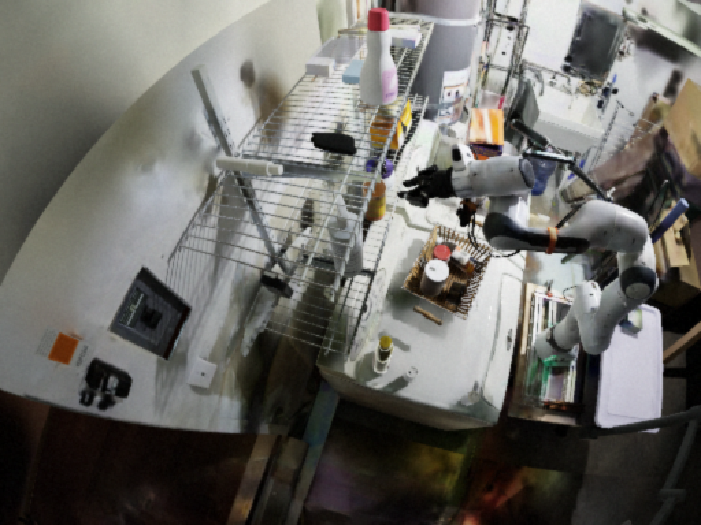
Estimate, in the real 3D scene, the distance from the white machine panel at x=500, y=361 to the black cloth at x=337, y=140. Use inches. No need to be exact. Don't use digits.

thirty-eight inches

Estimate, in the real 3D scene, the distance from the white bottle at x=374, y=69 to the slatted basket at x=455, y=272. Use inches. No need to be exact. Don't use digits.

thirty-three inches

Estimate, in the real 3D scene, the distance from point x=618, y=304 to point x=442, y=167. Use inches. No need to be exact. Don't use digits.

forty-two inches

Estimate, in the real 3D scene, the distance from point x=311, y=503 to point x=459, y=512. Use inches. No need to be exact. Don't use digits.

thirty-five inches

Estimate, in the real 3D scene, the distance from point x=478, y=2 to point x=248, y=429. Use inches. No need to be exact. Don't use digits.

eighty-five inches

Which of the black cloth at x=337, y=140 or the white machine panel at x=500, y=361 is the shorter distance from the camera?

the black cloth

